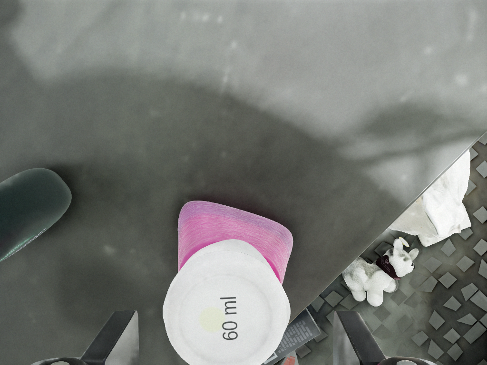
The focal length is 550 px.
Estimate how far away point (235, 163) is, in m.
0.267
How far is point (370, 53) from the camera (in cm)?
26.2
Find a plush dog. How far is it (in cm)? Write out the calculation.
Position in the image: (377, 283)
Edge pixels: (353, 296), (408, 244)
Size in the image = √((408 − 353)² + (296 − 244)²) = 76 px
True size ≈ 16.0 cm
Distance = focal length × true size / size in the image = 550 × 16.0 / 76 = 115.8 cm
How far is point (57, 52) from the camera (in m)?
0.261
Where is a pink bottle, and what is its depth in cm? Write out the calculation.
Position in the image: (240, 294)
Edge pixels: (173, 278), (288, 298)
Size in the image = √((288 − 173)² + (298 − 278)²) = 117 px
True size ≈ 3.6 cm
Distance = focal length × true size / size in the image = 550 × 3.6 / 117 = 16.9 cm
